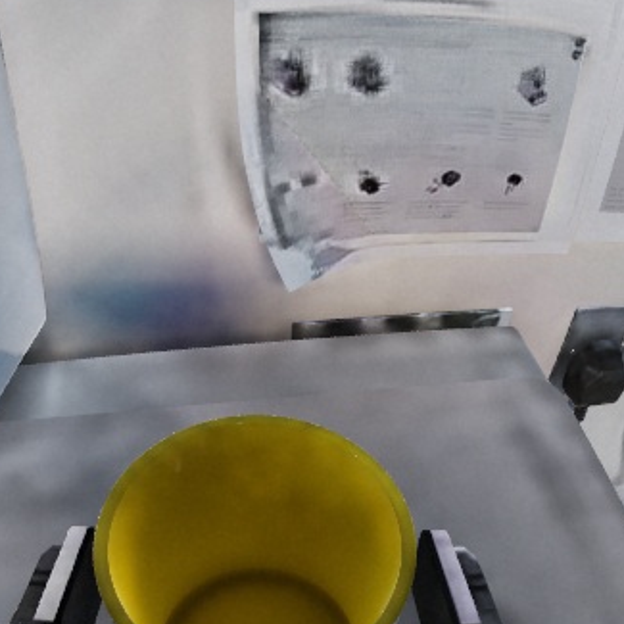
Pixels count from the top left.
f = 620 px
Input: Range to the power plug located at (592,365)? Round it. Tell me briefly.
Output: The power plug located at (592,365) sits about 42 cm away.
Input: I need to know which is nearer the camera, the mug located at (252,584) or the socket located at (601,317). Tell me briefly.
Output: The mug, I think.
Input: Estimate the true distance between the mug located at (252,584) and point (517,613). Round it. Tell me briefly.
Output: About 11 cm.
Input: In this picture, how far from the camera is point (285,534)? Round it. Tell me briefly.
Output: The camera is 21 cm from point (285,534).
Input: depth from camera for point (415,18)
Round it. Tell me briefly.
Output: Estimated at 27 cm.
